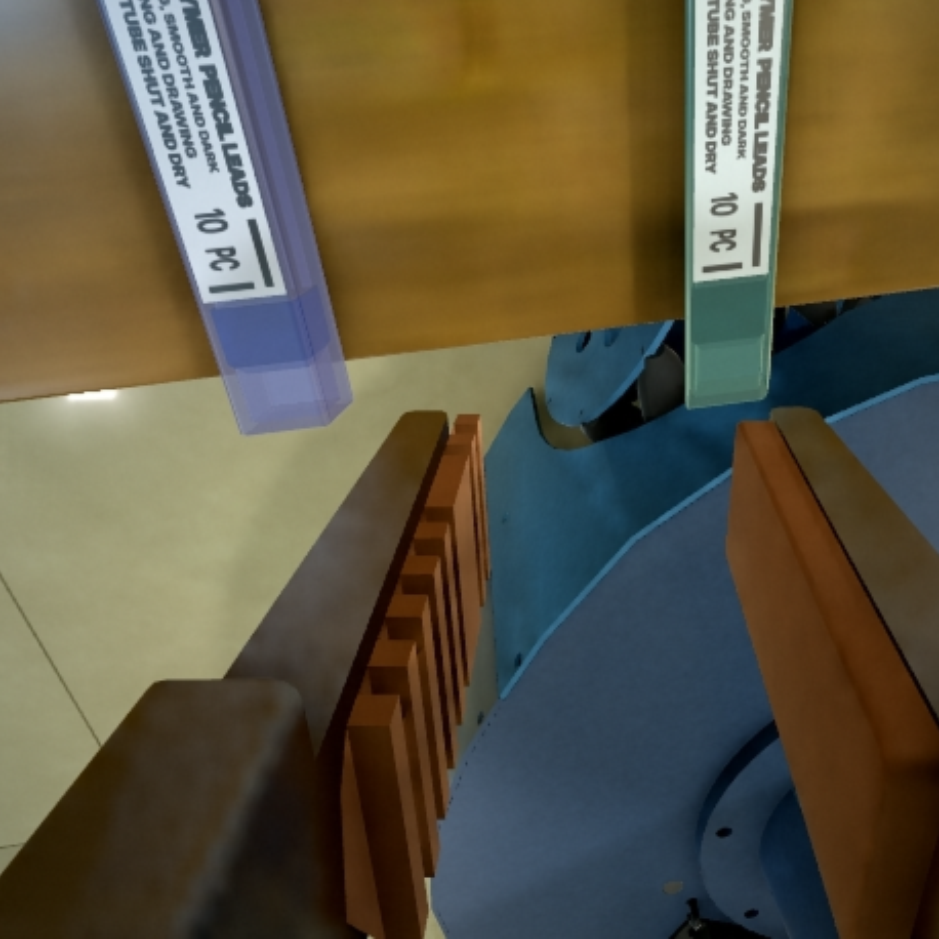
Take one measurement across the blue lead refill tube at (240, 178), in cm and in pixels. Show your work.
True span ≈ 1.2 cm
Edge pixels: (164, 204), (297, 159)
Apparent span = √((297 - 164)² + (204 - 159)²) = 140 px
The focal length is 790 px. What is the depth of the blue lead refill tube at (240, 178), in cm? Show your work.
Distance from the camera = focal length · true span / apparent span = 790 · 1.2 / 140 = 6.8 cm
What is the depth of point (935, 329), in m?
0.337
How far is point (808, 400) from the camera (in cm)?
32.2
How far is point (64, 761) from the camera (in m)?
0.712
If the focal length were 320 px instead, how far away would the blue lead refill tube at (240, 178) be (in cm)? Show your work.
Distance from the camera = focal length · true span / apparent span = 320 · 1.2 / 140 = 2.7 cm
